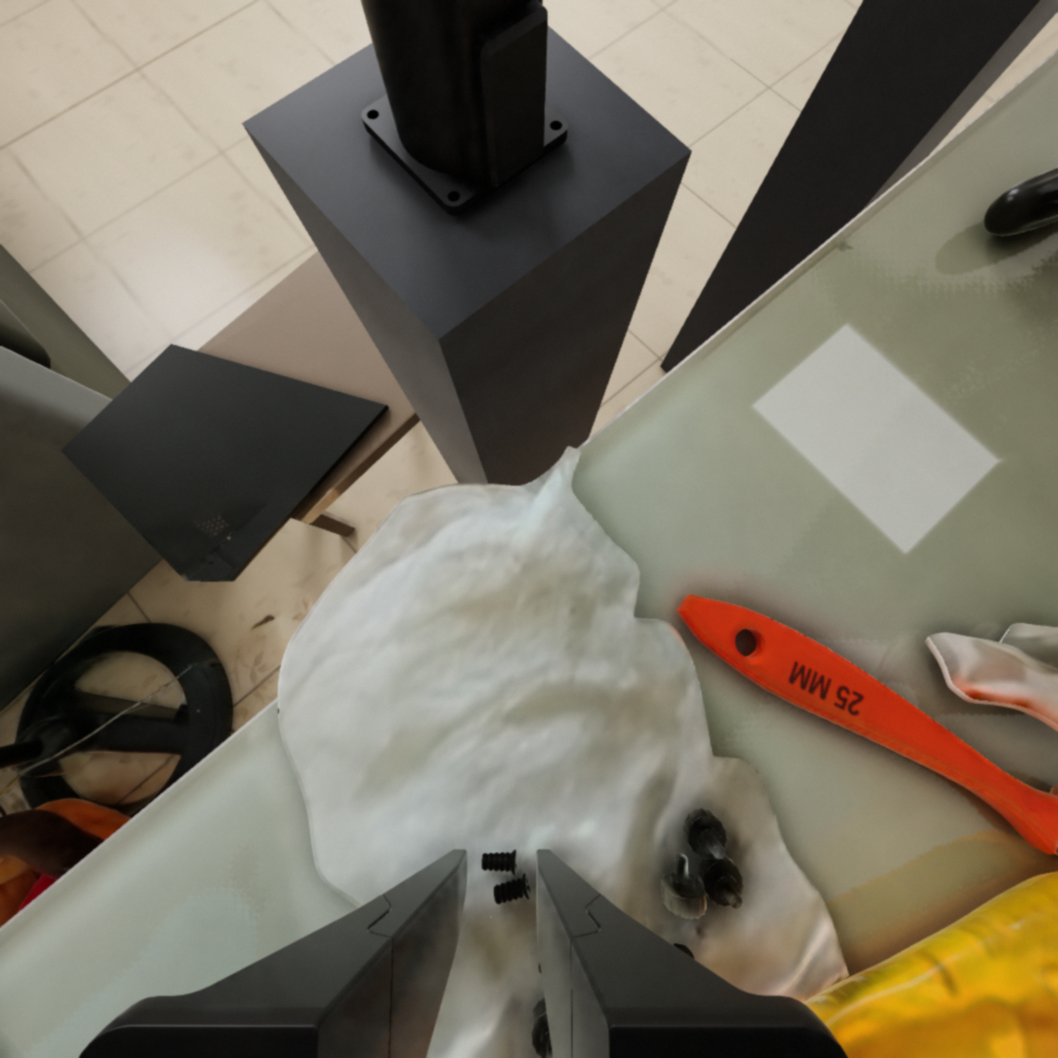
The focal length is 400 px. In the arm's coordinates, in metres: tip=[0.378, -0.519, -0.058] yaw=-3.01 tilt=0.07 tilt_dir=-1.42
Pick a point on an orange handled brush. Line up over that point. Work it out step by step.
Orange handled brush: at (820, 680)
Where the gripper would land: (502, 855)
Offset right in the picture: about 0.099 m
Offset up in the picture: about 0.049 m
Picture right, in the arm's axes = (cos(yaw), sin(yaw)) = (cos(-3.01), sin(-3.01)) = (-0.991, -0.131)
Picture up, in the arm's axes = (-sin(yaw), cos(yaw)) = (0.131, -0.991)
Move = offset right * picture right + offset up * picture up = 0.099 * (-0.991, -0.131) + 0.049 * (0.131, -0.991) = (-0.092, -0.062) m
New position = tip + move = (0.378, -0.519) + (-0.092, -0.062) = (0.286, -0.581) m
Distance to move = sqrt((-0.092)^2 + (-0.062)^2) = 0.111 m
Already lined up (within 0.02 m)? 0.111 >= 0.02, so no
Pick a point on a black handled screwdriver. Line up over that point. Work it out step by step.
Black handled screwdriver: at (1024, 213)
Where the gripper would land: (502, 855)
Offset right in the picture: about 0.191 m
Offset up in the picture: about 0.216 m
Picture right, in the arm's axes = (cos(yaw), sin(yaw)) = (cos(-3.01), sin(-3.01)) = (-0.991, -0.131)
Picture up, in the arm's axes = (-sin(yaw), cos(yaw)) = (0.131, -0.991)
Move = offset right * picture right + offset up * picture up = 0.191 * (-0.991, -0.131) + 0.216 * (0.131, -0.991) = (-0.161, -0.239) m
New position = tip + move = (0.378, -0.519) + (-0.161, -0.239) = (0.217, -0.758) m
Distance to move = sqrt((-0.161)^2 + (-0.239)^2) = 0.288 m
Already lined up (within 0.02 m)? 0.288 >= 0.02, so no
